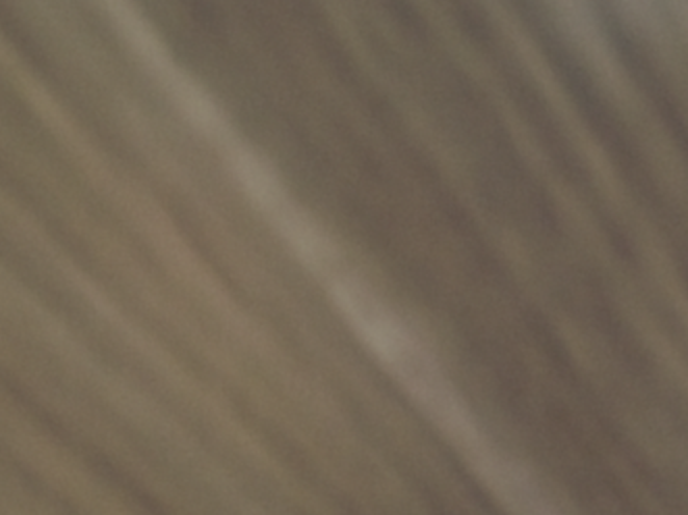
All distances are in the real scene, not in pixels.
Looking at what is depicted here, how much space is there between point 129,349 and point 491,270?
3.7cm

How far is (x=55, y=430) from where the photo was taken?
0.547 ft

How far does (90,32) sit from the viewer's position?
14.4 centimetres

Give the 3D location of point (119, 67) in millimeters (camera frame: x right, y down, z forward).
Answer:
(-20, -17, 145)

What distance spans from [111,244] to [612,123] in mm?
49

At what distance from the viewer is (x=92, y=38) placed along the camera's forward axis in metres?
0.14

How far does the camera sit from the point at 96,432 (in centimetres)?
16.7

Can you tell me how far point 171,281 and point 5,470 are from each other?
1.20 inches

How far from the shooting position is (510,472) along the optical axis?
0.17 meters

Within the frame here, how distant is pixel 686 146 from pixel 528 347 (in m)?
0.03

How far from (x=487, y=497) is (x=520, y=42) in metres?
0.05

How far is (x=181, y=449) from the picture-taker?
0.17 meters

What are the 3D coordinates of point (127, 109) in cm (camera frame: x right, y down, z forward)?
(-1.9, -1.3, 14.7)

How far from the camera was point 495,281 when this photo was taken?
154 millimetres

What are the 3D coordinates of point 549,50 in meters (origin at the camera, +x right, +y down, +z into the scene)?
(0.018, -0.018, 0.142)

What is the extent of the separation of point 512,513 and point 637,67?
53 millimetres

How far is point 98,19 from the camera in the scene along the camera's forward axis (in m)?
0.14

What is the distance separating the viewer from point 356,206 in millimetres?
151
